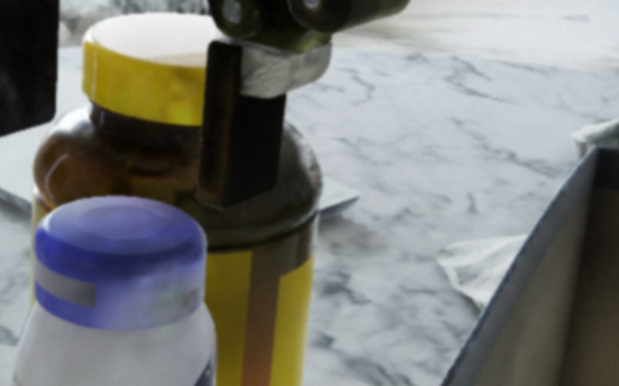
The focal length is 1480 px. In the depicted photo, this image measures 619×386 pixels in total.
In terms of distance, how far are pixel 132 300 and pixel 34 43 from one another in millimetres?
67

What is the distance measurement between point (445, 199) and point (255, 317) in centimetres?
37.4

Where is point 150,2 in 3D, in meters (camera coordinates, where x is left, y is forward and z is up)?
(0.171, 1.591, 0.205)

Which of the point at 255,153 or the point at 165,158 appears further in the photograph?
the point at 165,158

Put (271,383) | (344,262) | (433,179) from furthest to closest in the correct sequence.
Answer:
(433,179) → (344,262) → (271,383)

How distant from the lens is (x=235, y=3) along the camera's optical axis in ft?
0.966

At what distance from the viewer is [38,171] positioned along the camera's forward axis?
0.400 metres

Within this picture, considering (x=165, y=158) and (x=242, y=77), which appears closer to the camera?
(x=242, y=77)

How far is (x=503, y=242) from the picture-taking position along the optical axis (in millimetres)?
690

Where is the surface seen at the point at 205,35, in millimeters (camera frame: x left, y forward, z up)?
(29, 406, 43)

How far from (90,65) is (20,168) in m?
0.332

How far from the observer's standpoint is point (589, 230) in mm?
500

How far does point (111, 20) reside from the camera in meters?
0.413

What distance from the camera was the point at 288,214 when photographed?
15.52 inches

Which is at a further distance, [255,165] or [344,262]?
[344,262]

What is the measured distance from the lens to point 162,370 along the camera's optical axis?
33.3 centimetres

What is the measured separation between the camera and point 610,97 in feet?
3.160

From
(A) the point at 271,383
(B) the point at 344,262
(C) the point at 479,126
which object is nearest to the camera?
(A) the point at 271,383

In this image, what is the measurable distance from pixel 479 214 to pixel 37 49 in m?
0.426

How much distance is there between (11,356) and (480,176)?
0.322 metres

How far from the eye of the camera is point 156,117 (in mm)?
383

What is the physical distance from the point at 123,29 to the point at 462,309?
27.8cm

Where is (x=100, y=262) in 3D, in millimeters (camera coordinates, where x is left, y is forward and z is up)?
(46, 326, -15)
